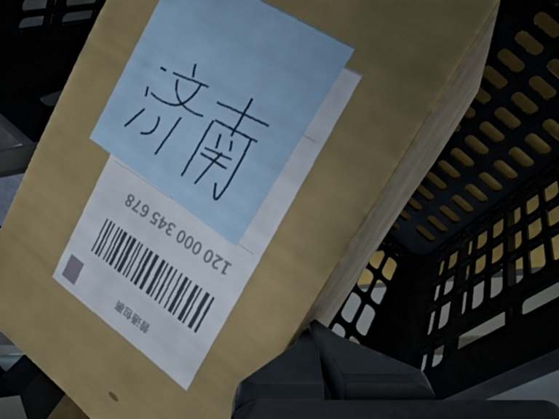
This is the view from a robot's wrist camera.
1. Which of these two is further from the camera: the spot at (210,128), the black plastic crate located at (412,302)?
The black plastic crate located at (412,302)
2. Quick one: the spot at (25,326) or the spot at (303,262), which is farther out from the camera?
The spot at (25,326)
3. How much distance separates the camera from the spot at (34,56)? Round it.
About 17 inches
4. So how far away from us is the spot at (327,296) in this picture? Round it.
About 6 inches
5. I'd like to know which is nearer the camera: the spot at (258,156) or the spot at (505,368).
The spot at (258,156)
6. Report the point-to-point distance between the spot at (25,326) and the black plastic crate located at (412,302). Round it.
About 15 inches
